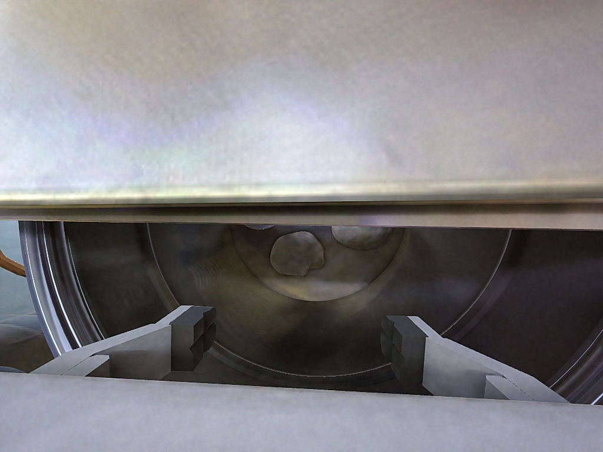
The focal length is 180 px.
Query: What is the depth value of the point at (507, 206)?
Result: Roughly 10.0 centimetres.
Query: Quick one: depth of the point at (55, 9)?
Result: Roughly 12.2 centimetres.
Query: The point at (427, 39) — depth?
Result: Roughly 9.5 centimetres.
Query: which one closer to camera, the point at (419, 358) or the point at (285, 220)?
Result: The point at (419, 358).
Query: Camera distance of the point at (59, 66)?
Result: Roughly 11.9 centimetres.
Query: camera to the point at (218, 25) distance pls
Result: Roughly 10.8 centimetres.
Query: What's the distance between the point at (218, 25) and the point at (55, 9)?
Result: Roughly 11.9 centimetres.
